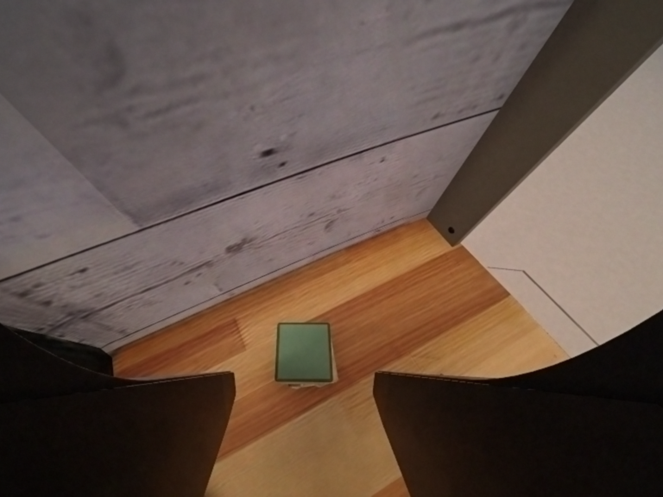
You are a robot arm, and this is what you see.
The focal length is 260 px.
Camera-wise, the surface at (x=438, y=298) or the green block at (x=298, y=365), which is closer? The green block at (x=298, y=365)
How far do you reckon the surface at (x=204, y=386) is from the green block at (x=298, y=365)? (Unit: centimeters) 6.6cm
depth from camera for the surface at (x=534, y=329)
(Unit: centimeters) 24.3cm
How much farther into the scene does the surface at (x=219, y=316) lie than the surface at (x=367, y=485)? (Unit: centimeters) 4.2cm
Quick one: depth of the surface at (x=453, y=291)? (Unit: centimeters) 25.3cm
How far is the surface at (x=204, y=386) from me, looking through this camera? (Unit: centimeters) 6.8cm
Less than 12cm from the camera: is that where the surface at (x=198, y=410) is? Yes
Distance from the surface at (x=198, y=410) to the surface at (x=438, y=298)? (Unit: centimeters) 22.4cm
